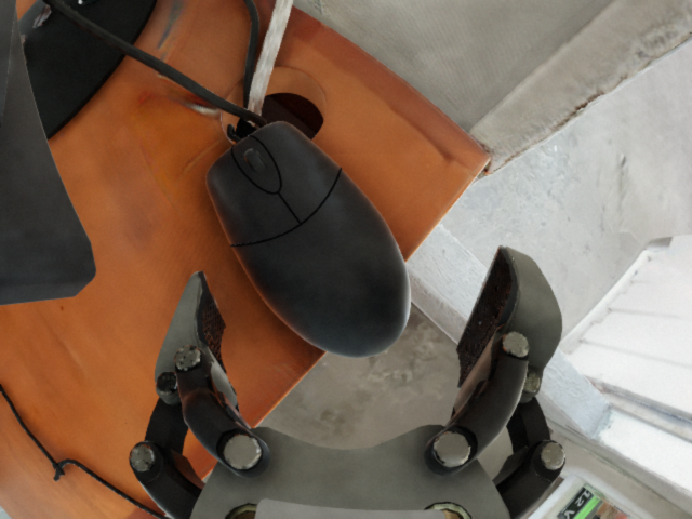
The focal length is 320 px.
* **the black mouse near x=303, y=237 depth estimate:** 11.1 centimeters
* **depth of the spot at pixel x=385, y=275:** 11.7 centimeters
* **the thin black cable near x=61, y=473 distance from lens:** 11.8 centimeters
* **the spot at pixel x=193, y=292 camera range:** 10.5 centimeters
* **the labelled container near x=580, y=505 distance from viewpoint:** 63.2 centimeters
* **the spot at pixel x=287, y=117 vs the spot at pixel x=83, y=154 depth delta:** 5.4 centimeters
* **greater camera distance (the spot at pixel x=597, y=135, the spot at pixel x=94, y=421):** the spot at pixel x=597, y=135
